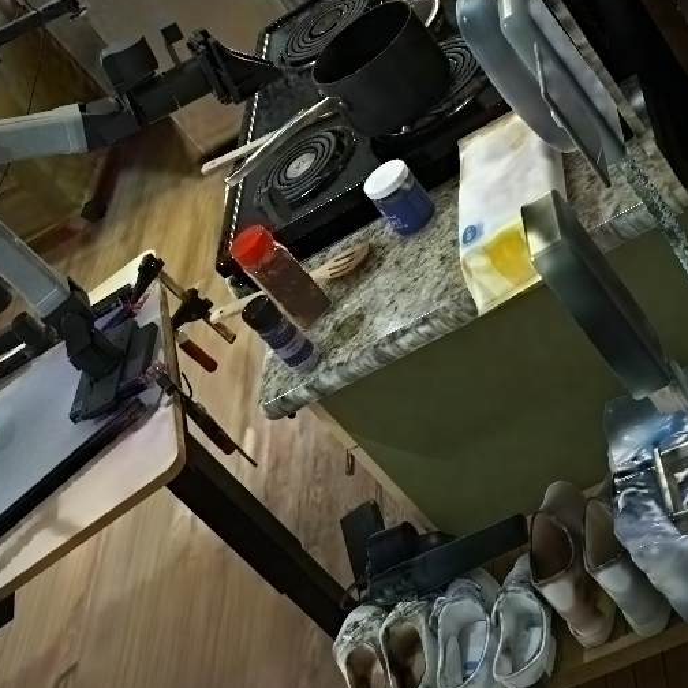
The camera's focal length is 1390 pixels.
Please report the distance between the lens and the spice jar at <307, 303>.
approx. 1.86m
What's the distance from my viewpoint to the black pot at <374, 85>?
approx. 1.91m
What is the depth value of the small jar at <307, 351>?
approx. 1.79m
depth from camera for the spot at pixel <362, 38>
approx. 2.05m
